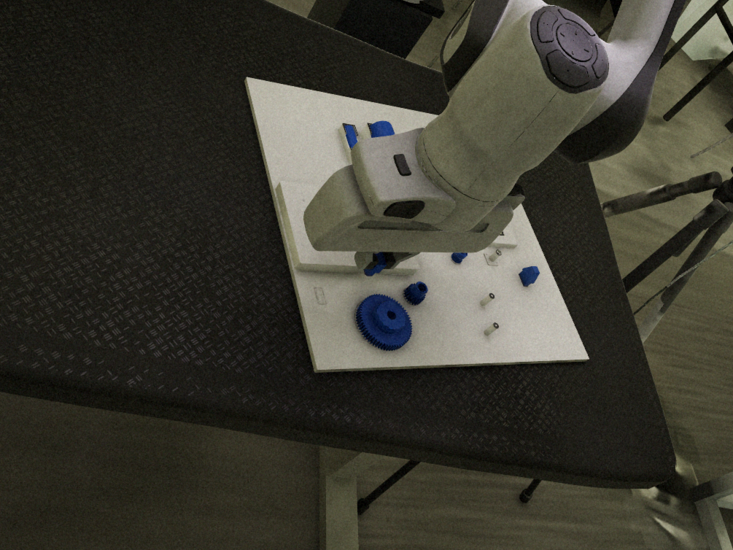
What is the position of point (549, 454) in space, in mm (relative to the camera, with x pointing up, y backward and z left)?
(-194, -767, -198)

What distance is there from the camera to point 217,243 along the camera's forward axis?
704mm

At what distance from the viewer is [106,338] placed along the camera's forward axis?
59.5cm

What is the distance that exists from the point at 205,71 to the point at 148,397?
415 mm

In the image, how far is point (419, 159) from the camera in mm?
572

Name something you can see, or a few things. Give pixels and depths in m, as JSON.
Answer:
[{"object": "light stand", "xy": [726, 202], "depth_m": 1.099}]

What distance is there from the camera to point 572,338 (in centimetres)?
88.5

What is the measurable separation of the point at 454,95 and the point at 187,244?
0.299 metres

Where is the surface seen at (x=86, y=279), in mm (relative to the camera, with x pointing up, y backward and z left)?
(-4, -615, 242)

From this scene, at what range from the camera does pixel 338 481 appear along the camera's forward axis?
56.78 inches

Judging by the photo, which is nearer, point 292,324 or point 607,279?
point 292,324

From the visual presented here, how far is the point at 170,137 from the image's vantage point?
74.8 centimetres

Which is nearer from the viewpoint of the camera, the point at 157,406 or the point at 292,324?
the point at 157,406

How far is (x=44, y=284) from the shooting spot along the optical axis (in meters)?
0.594

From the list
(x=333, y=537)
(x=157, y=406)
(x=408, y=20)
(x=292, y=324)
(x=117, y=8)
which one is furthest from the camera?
(x=333, y=537)

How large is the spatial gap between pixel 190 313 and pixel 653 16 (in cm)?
47.3

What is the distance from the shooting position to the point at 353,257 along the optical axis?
2.479 ft

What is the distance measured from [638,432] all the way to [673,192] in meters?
0.490
